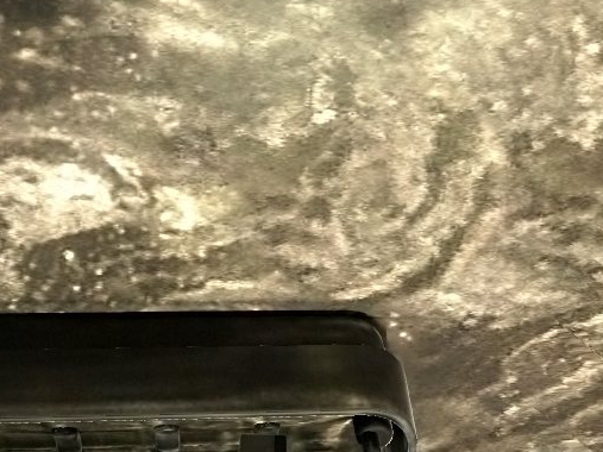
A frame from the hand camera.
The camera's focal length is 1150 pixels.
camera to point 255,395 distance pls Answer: 32.2 cm
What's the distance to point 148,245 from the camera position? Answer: 33.8 cm
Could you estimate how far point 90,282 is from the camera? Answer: 34.4 cm
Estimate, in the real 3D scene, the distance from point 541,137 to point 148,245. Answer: 11.8 cm
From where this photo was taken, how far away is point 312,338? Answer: 34.9 cm
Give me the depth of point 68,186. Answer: 32.4 cm
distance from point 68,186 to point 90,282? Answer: 3.5 cm
